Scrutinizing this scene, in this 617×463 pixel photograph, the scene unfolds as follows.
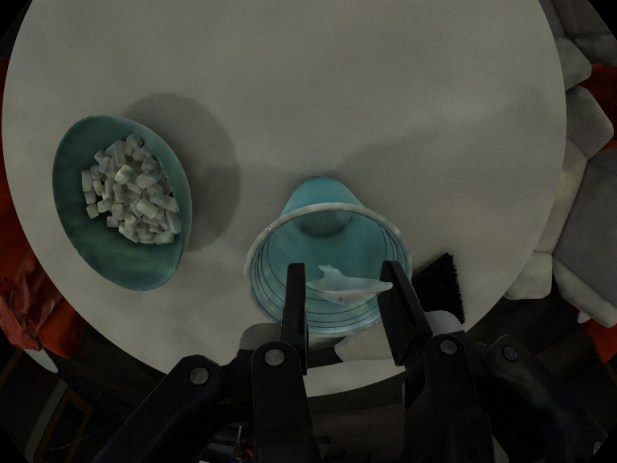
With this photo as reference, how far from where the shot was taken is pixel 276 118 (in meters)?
0.20

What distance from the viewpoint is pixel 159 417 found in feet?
0.12

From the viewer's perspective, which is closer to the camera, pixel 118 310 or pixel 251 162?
pixel 251 162

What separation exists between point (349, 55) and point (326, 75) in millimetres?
28

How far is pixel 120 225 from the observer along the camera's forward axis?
221 mm

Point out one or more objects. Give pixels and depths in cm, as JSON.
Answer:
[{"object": "plastic spoon", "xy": [339, 293], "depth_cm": 6.2}, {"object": "teal bowl", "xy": [121, 252], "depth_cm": 23.3}]

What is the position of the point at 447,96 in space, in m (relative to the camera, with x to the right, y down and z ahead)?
(0.131, -0.127, 0.187)

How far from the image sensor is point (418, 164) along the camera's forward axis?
219 mm

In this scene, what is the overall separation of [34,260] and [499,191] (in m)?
1.20

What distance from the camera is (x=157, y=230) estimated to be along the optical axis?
0.23 metres

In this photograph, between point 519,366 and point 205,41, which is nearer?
point 519,366

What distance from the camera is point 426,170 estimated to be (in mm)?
222

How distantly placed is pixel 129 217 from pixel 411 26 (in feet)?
1.08

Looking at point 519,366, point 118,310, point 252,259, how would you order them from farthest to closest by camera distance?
point 118,310
point 252,259
point 519,366

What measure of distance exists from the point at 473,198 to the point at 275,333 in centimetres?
26.3

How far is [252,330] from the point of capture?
67 millimetres

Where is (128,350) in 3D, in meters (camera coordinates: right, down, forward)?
(-0.372, 0.244, 0.381)

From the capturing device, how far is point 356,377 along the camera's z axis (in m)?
0.39
